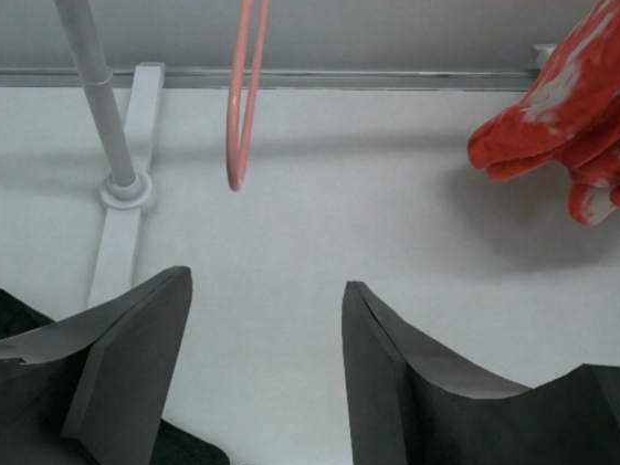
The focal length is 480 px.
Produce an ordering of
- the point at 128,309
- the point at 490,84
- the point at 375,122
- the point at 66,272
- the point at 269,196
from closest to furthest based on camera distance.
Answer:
the point at 128,309 < the point at 66,272 < the point at 269,196 < the point at 375,122 < the point at 490,84

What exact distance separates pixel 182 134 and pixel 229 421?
31.1 cm

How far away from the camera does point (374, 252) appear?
46.6 centimetres

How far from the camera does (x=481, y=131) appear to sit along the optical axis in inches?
16.73

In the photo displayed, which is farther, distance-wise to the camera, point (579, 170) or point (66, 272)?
point (66, 272)

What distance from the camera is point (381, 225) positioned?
19.01 inches

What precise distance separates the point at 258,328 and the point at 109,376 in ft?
1.120

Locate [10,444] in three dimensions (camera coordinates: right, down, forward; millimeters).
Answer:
(-38, 27, 58)

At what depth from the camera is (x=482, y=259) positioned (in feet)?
1.548

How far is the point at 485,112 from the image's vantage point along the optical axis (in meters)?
0.578

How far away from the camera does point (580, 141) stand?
336 mm

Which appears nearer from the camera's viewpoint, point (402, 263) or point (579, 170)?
point (579, 170)

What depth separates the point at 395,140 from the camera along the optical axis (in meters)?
0.544

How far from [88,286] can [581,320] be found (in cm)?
44.3

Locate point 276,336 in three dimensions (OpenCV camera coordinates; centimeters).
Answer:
(-3.0, 9.0, 41.5)

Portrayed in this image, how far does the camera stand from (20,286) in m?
0.418

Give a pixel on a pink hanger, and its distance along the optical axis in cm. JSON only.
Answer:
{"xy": [234, 96], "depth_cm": 12.8}

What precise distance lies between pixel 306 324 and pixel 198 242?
0.131 metres
